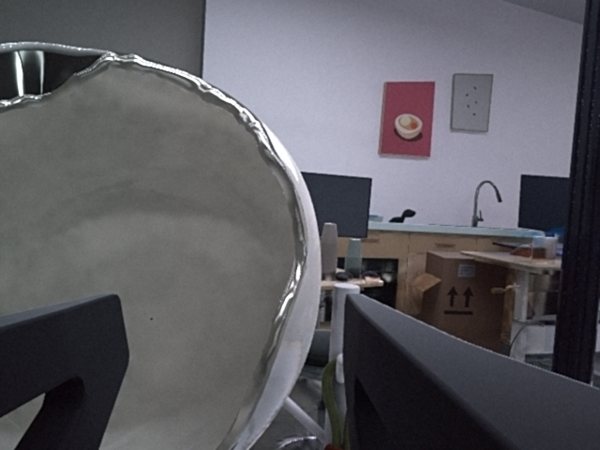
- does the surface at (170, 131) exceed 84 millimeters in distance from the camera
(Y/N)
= Y
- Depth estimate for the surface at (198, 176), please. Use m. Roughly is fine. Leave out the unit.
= 0.17
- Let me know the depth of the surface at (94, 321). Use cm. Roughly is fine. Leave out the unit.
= 6
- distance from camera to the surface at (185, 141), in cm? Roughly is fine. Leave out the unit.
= 16
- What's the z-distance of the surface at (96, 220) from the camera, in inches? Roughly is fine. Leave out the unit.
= 7
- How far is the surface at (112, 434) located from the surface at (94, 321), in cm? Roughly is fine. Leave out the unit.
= 10
